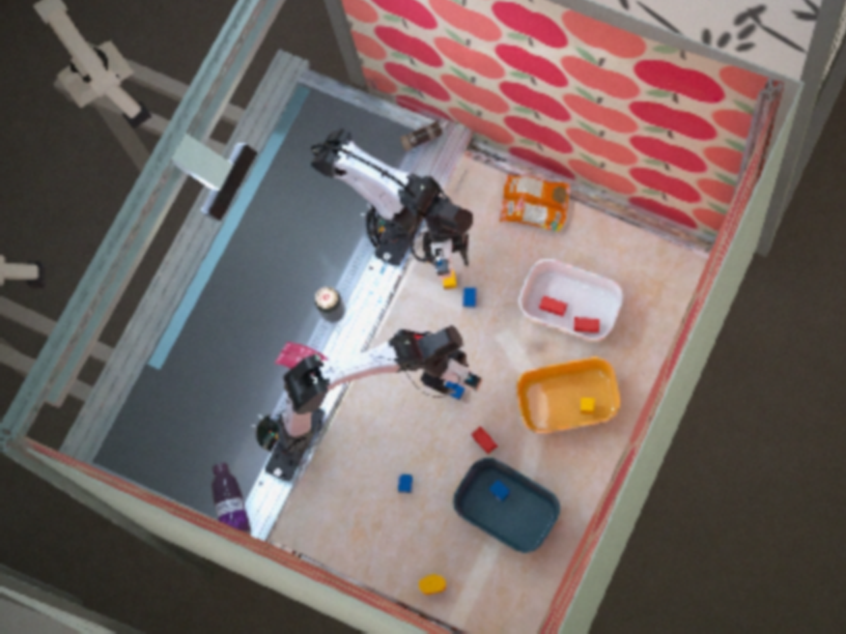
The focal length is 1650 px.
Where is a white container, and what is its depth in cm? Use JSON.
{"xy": [550, 280], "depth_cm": 417.1}
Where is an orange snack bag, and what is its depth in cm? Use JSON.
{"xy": [519, 208], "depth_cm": 420.6}
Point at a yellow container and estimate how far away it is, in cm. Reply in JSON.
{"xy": [558, 396], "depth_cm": 407.9}
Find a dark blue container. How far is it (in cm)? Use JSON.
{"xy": [525, 527], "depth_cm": 398.5}
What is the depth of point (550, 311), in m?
4.137
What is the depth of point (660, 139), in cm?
379.0
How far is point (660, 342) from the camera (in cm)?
411.5
